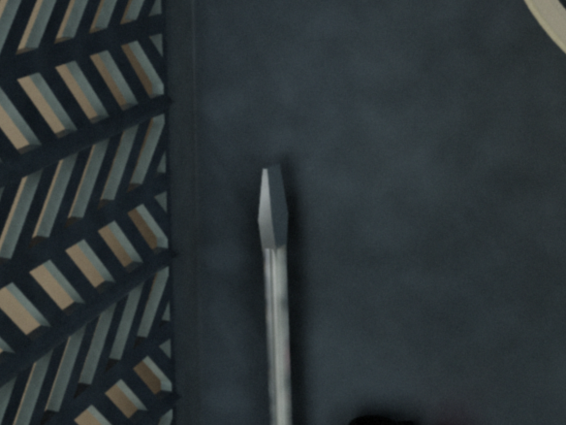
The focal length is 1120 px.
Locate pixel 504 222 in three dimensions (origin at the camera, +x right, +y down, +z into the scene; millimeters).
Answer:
(44, 2, 220)

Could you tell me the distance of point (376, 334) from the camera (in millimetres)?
236

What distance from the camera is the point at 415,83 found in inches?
8.61

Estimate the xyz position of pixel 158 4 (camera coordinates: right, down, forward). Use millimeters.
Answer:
(-26, -43, 227)

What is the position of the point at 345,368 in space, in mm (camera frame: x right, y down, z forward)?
(13, 33, 240)

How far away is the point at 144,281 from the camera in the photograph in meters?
0.234

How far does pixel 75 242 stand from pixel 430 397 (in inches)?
3.24

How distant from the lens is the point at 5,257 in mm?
188

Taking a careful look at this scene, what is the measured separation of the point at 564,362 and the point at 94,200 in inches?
3.86

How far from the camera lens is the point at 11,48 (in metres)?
0.182

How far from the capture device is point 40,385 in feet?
0.659

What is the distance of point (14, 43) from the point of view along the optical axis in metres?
0.182

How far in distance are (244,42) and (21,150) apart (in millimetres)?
58

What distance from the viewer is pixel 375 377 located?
23.9 centimetres

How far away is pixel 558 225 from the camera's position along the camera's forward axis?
0.217 m
